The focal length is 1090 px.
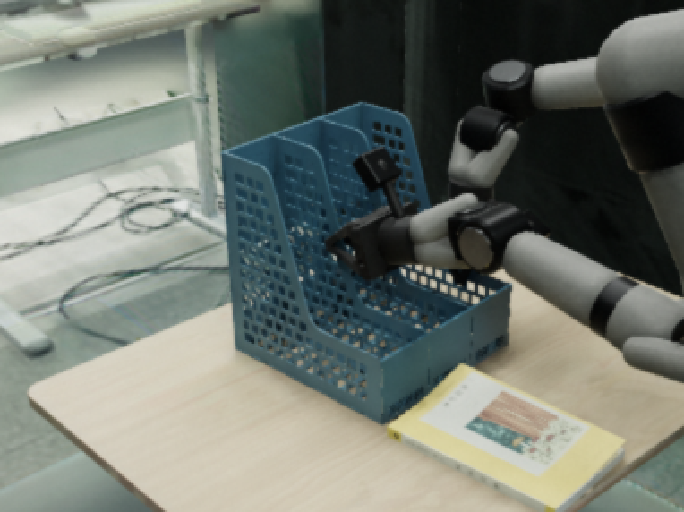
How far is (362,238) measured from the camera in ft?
4.09

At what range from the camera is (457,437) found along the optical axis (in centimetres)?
121.9

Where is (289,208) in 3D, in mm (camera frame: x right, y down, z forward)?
(-67, -60, 1386)

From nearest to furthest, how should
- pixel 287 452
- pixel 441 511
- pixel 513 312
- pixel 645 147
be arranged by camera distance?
pixel 645 147 → pixel 441 511 → pixel 287 452 → pixel 513 312

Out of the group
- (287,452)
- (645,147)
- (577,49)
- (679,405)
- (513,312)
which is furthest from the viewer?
(577,49)

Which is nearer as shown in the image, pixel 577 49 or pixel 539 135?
pixel 577 49

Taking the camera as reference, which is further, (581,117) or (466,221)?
(581,117)

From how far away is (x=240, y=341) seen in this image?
4.633 feet

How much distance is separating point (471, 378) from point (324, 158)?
35.0 cm

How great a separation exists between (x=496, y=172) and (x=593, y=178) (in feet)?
4.98

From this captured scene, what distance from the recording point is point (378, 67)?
3.14 m

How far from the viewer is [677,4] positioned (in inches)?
99.26

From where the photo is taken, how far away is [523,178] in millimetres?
2947

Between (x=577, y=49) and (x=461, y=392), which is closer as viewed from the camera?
(x=461, y=392)

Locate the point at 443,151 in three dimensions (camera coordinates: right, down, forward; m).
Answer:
(0.266, -0.275, 2.892)

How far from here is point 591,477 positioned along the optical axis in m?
1.16

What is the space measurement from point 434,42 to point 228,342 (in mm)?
1499

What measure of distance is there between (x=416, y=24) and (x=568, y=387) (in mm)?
1613

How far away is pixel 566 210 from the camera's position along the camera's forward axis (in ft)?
9.42

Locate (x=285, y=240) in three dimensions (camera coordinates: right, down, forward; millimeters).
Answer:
(-66, -18, 1279)

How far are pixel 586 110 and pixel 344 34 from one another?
30.74 inches

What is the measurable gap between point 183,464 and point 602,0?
184.4 cm

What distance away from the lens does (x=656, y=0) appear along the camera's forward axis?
2.53 meters
